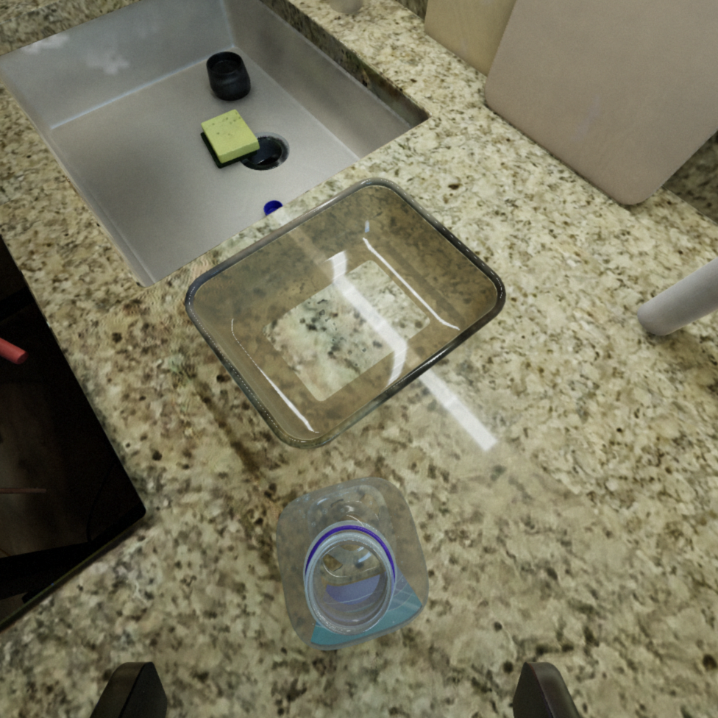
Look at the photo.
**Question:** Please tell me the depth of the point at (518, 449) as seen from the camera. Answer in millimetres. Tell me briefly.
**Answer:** The scene depth at the point at (518, 449) is 293 mm.

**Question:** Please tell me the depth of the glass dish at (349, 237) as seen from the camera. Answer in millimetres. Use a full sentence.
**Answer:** The scene depth at the glass dish at (349, 237) is 359 mm.

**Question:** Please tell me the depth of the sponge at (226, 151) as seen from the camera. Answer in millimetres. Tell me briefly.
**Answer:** The scene depth at the sponge at (226, 151) is 573 mm.

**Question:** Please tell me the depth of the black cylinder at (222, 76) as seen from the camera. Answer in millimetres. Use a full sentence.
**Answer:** The scene depth at the black cylinder at (222, 76) is 612 mm.

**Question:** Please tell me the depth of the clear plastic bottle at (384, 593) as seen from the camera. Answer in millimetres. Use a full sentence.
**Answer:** The scene depth at the clear plastic bottle at (384, 593) is 106 mm.

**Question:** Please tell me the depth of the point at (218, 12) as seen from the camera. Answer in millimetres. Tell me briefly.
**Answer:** The scene depth at the point at (218, 12) is 649 mm.

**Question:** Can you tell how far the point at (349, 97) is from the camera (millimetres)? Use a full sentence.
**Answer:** Along the camera's viewing axis, the point at (349, 97) is 531 mm out.

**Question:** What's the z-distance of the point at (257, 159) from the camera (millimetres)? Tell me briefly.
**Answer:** The point at (257, 159) sits 643 mm from the camera.

